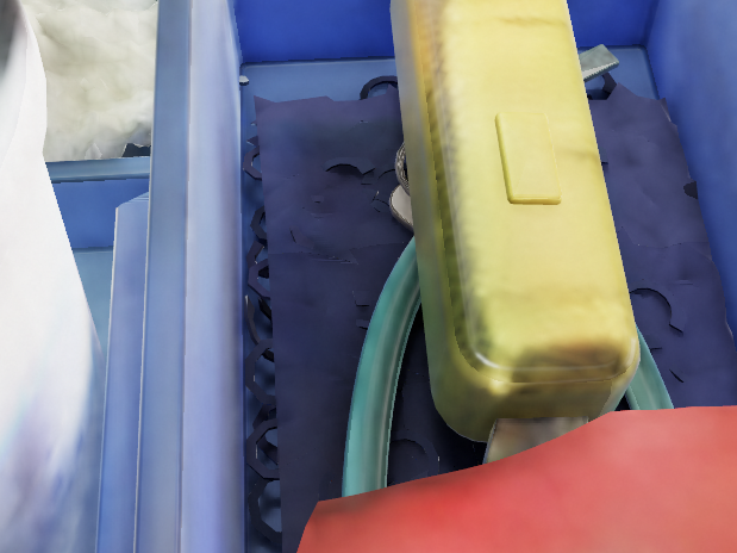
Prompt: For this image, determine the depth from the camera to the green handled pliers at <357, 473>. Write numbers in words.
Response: Two hundred forty-four millimetres.

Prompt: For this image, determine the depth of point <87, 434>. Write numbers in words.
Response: One hundred ninety-nine millimetres.

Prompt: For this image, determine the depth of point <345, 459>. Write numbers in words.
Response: Two hundred forty-eight millimetres.

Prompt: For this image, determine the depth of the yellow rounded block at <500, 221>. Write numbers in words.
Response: Two hundred forty-five millimetres.

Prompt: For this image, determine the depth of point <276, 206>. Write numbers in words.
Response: Two hundred ninety-seven millimetres.

